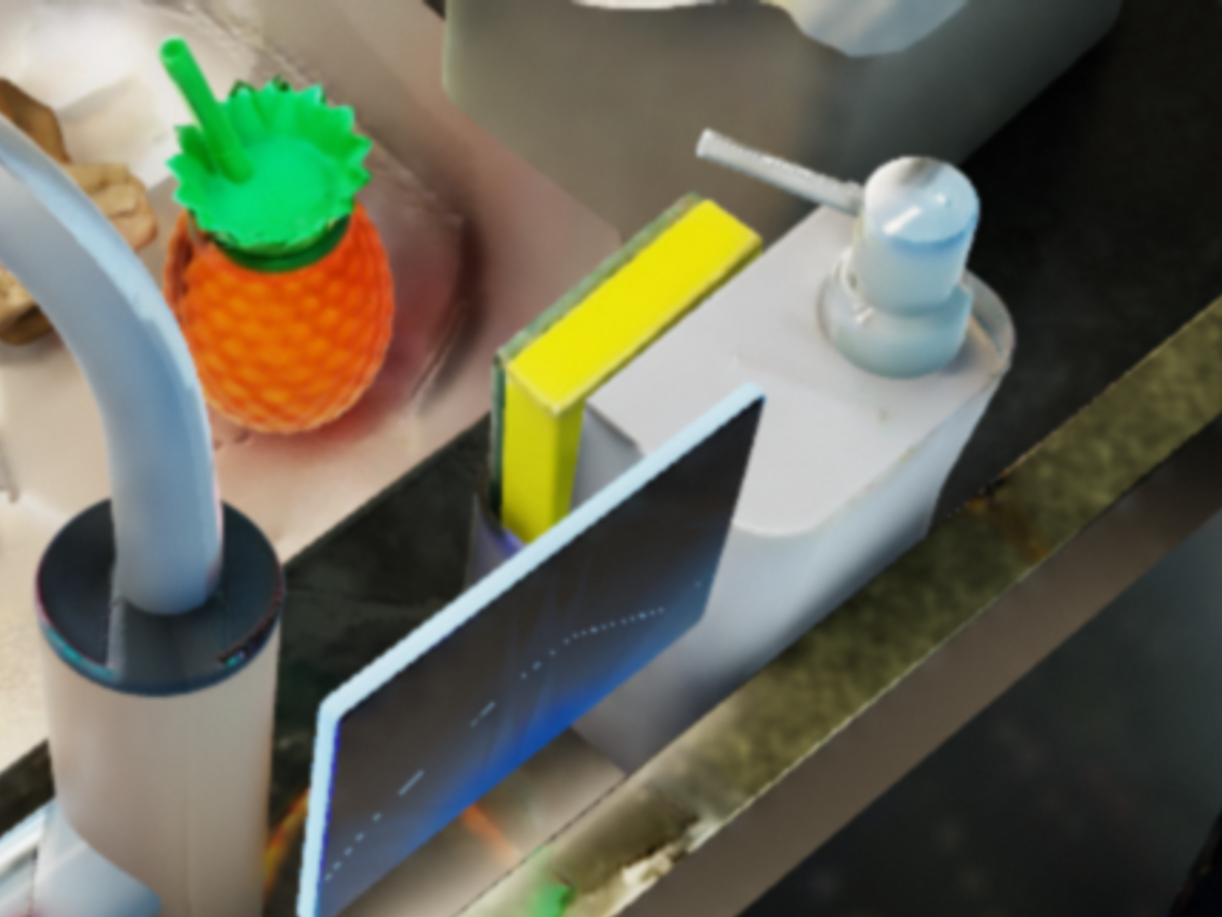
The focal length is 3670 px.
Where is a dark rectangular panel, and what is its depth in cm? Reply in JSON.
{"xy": [495, 649], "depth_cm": 73.3}
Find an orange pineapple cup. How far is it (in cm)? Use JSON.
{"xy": [224, 321], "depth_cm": 119.4}
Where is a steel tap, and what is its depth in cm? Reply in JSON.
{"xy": [152, 721], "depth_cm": 84.4}
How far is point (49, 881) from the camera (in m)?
0.912
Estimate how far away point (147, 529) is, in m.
0.806
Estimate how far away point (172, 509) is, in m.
0.799
